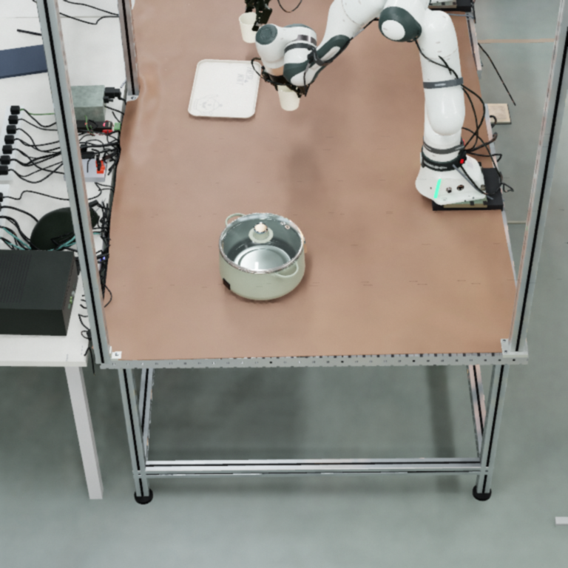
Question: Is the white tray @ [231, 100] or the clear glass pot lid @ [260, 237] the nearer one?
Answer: The clear glass pot lid.

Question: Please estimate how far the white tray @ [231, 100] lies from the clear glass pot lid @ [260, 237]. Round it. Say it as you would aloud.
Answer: Three feet.

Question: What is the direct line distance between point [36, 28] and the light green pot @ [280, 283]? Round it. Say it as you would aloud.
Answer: Five feet.

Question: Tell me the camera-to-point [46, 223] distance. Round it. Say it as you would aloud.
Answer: Fourteen feet.

